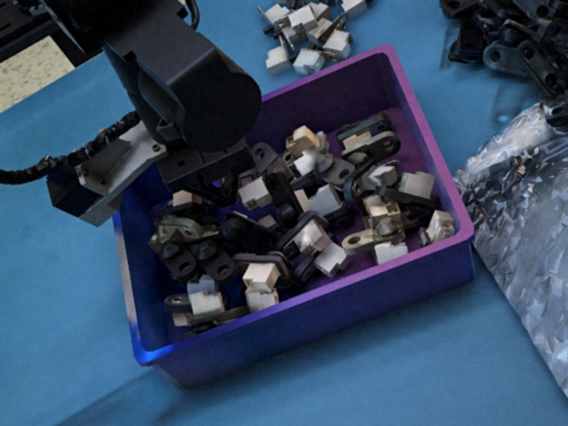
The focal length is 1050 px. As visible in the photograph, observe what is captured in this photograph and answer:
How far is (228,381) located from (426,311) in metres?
0.16

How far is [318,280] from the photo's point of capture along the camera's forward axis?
2.630ft

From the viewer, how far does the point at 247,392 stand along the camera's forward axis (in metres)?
0.77

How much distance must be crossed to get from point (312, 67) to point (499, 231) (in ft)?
0.84

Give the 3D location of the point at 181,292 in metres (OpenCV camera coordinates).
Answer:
(-0.082, 0.064, 0.847)

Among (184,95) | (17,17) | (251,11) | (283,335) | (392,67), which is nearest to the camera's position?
(184,95)

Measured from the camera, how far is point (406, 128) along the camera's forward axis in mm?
853

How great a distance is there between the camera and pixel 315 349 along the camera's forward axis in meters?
0.77

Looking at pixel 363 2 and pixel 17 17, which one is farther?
pixel 17 17

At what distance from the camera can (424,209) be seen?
30.58 inches

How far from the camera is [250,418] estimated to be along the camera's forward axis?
0.76 metres

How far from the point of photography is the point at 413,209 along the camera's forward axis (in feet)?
2.55

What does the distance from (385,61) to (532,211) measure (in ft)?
0.57

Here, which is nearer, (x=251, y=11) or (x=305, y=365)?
(x=305, y=365)

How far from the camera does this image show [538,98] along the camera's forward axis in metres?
0.82

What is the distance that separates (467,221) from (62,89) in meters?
0.51

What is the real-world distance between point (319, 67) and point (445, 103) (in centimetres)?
12.9

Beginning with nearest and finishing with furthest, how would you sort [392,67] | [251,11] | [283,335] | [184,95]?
[184,95] < [283,335] < [392,67] < [251,11]

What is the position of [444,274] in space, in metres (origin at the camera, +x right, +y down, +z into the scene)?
(0.112, 0.043, 0.736)

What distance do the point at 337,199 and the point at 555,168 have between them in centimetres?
16.4

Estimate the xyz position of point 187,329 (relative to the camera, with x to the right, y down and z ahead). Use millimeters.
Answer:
(-75, 91, 823)

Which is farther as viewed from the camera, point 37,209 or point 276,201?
point 37,209

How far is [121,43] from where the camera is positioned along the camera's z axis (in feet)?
2.13
